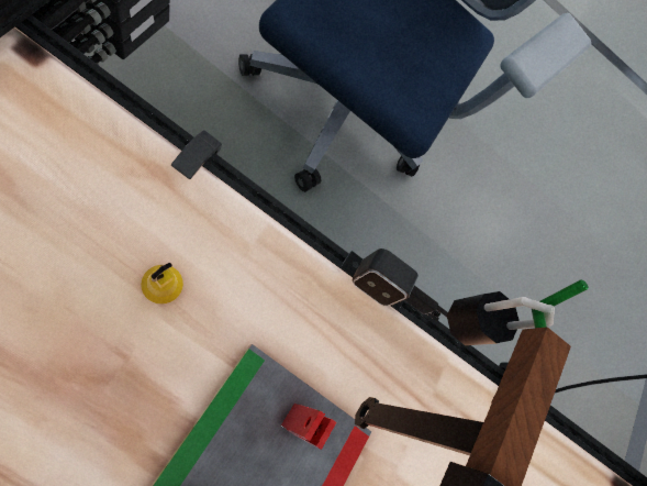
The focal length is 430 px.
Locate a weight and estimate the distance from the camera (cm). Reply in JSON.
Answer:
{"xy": [481, 328], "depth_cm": 22.2}

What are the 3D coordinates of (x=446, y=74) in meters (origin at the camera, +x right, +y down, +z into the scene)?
(0.309, -0.424, 1.099)

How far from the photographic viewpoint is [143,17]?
537mm

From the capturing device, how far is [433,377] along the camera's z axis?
1.491ft

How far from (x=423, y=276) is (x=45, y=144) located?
125.0 cm

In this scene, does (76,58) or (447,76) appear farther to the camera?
(447,76)

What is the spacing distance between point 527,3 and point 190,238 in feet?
3.547

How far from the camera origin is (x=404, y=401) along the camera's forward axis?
0.437m

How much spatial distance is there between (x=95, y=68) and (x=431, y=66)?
875 mm

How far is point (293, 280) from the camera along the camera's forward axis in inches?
16.89

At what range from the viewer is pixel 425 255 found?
1492mm

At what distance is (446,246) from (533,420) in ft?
4.629

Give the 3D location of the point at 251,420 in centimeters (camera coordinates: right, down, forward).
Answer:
(-6.2, 15.2, 36.9)

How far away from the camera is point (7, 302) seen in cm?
34.1

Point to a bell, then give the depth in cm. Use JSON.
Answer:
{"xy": [168, 287], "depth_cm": 36.2}

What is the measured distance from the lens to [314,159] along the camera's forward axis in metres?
1.310

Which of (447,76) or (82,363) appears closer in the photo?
(82,363)

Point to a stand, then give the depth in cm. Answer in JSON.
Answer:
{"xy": [276, 462], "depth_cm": 36.7}

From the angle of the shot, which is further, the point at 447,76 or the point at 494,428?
the point at 447,76

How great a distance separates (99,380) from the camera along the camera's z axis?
350 mm
